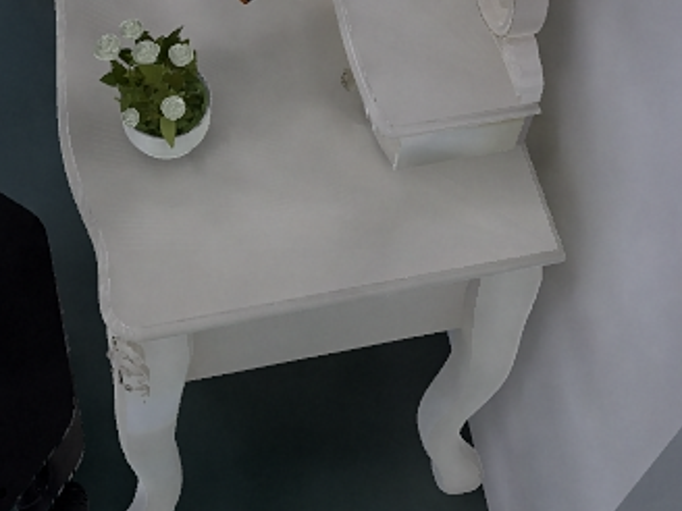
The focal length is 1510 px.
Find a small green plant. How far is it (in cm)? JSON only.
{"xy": [167, 90], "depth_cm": 146.1}
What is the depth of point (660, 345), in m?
1.335
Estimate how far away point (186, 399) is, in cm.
219.7
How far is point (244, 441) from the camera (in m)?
2.163
